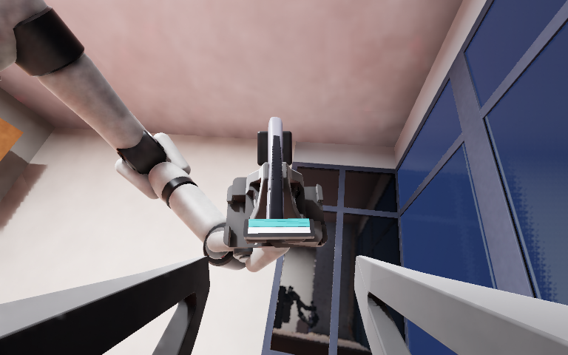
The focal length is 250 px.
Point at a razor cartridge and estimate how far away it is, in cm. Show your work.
Location: (262, 228)
Edge pixels: (243, 229), (314, 229)
Span in pixels = 314 - 243 = 71 px
True span ~ 4.0 cm
Distance = focal length * true span / span in pixels = 250 * 4.0 / 71 = 14.1 cm
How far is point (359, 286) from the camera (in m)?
0.091
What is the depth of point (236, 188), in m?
0.252
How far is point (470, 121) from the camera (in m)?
1.222
